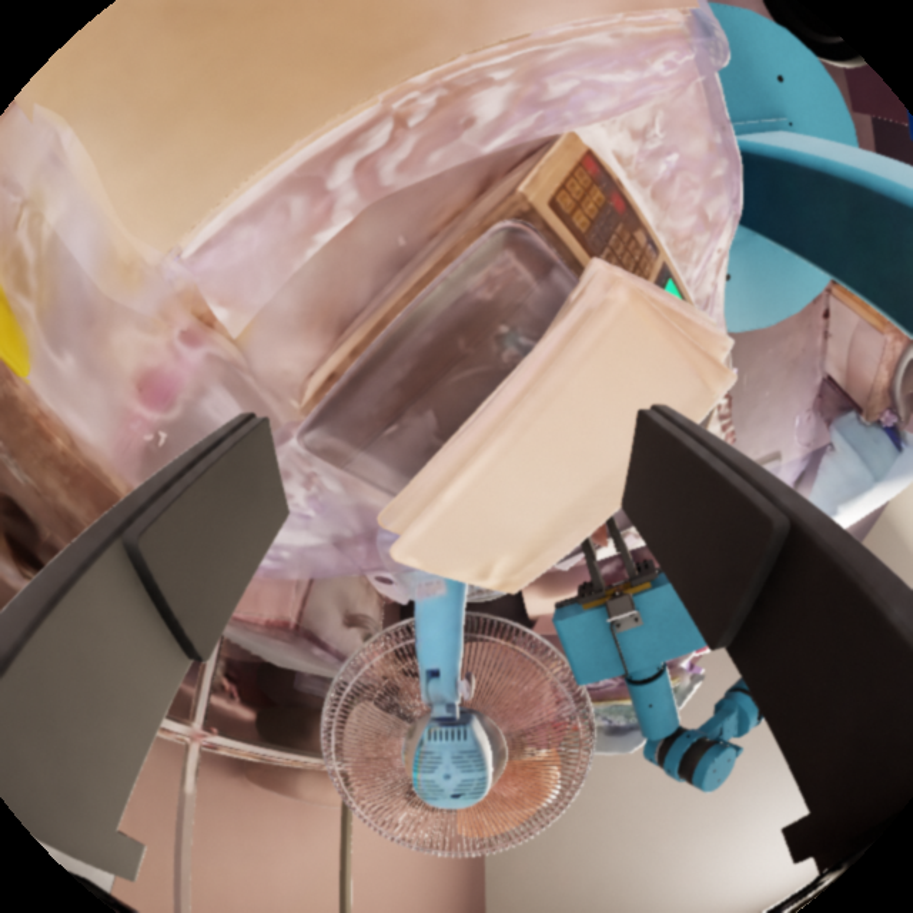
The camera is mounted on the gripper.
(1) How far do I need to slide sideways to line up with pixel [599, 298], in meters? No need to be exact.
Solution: 0.08 to the right
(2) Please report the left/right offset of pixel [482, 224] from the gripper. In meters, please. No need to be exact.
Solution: 0.02 to the right
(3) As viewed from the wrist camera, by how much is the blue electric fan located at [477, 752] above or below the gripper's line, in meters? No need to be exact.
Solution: 0.41 down
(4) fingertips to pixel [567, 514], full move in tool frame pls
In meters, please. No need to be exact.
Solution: 0.08 to the right, 0.11 down and 0.15 forward
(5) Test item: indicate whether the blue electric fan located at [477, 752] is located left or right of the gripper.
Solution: right
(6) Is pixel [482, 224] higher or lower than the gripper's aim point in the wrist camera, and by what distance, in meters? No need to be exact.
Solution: 0.07 up
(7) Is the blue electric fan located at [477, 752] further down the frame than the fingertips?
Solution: yes
